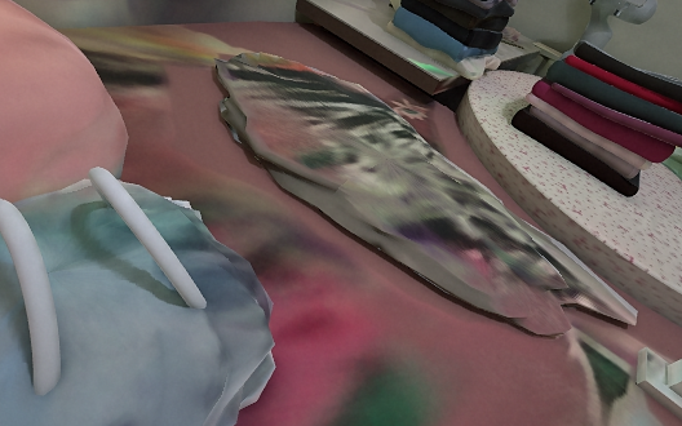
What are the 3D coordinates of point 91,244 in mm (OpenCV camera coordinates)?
(-226, 26, 337)

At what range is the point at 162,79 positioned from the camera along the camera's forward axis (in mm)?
738

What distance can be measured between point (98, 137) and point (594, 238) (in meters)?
0.835

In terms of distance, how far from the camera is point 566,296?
23.26 inches

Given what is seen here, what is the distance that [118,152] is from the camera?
0.488 meters

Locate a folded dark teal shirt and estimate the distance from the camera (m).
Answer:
(656, 115), 0.719 m

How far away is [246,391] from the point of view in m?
0.367

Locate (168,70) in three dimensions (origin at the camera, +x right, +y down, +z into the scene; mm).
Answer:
(-374, -316, 768)

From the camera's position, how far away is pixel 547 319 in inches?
21.50

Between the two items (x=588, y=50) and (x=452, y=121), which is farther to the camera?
(x=452, y=121)

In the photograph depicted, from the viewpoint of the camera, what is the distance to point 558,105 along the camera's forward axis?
2.745 ft

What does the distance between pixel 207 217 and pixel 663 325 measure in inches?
32.21

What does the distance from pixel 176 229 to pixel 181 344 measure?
0.133 m

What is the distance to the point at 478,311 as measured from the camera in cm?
54.4

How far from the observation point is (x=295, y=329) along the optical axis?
451 millimetres

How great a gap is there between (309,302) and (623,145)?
2.686 ft

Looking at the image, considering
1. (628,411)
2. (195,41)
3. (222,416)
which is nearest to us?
(222,416)

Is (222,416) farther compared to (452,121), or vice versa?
(452,121)
